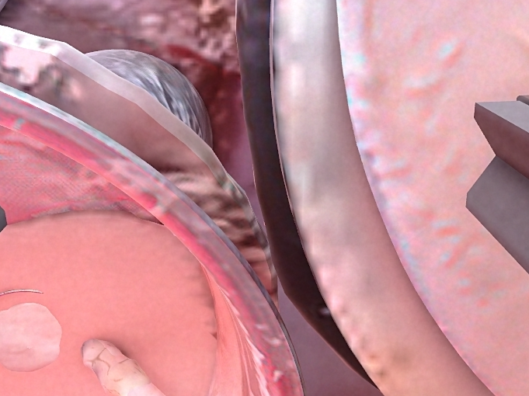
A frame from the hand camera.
Left or right: where is the stirring utensil at (x=144, y=395) relative to the jaws? Format: JSON

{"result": "left"}

Could you estimate how far the stirring utensil at (x=144, y=395) is from the camera? [centimeters] Format: JSON

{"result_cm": 43.7}

How far are you from the point at (x=281, y=231)? Measure from the fingertips. [centimeters] Format: JSON

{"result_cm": 8.4}

Report the distance the point at (x=270, y=325) lies ahead of the fingertips along the gripper's heading. [centimeters] Format: JSON

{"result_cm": 17.1}

The point at (x=270, y=325): lateral and vertical shift needed to align the TCP? [centimeters] Format: JSON Use signs: + is right and up.

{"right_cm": 1.5, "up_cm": -15.8}

What vertical offset, in the gripper frame, lies between the stirring utensil at (x=144, y=395) and the gripper's approach axis? [centimeters] Format: JSON Use signs: + is up.

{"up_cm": -26.9}

